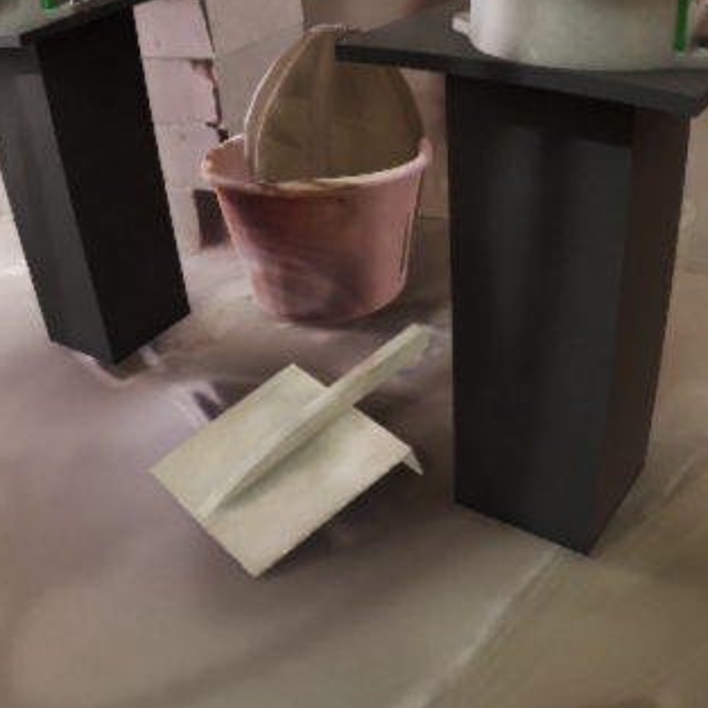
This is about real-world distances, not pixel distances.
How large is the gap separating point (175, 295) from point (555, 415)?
58.7 cm

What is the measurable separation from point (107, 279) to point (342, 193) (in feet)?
0.95

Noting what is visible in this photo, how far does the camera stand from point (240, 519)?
0.80 meters

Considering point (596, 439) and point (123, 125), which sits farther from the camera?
point (123, 125)

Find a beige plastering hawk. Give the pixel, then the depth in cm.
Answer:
(295, 480), 82.2 cm

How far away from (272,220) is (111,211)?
18.5cm

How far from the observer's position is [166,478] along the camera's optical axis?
0.87 m

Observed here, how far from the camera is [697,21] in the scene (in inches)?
21.39

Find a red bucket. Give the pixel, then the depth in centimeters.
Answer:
[322, 252], 102.1 centimeters

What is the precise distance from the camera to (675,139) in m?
0.60

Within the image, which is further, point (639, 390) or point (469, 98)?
point (639, 390)

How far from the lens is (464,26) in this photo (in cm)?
56.2

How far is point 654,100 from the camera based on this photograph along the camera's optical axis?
0.45 m

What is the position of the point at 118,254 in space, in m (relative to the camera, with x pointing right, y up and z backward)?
(-0.274, 0.120, -1.008)

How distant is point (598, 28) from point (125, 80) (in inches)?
24.54

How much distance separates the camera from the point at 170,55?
1.14 meters

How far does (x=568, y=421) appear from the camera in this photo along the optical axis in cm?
67.2

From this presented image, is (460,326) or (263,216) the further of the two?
(263,216)

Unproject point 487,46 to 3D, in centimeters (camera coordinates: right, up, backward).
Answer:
(7.9, 19.0, -51.7)
